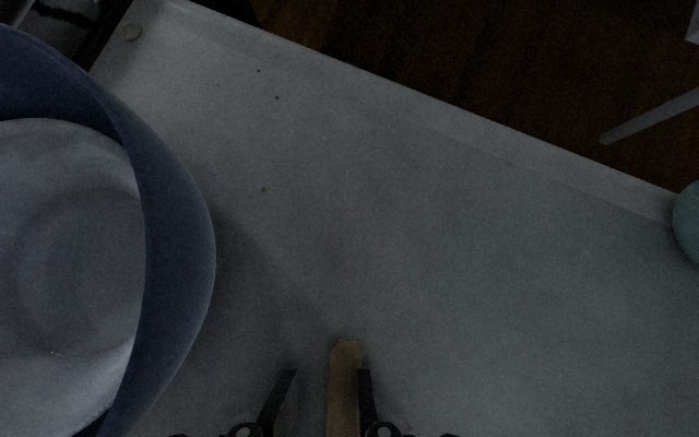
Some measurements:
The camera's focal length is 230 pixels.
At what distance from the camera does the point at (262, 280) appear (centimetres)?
approximately 12.9 cm
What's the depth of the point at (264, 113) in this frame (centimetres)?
approximately 14.1 cm
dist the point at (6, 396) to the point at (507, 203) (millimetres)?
approximately 257 mm
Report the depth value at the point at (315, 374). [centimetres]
approximately 12.3 cm
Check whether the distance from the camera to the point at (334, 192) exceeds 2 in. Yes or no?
yes
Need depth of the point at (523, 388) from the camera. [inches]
approximately 4.7 in
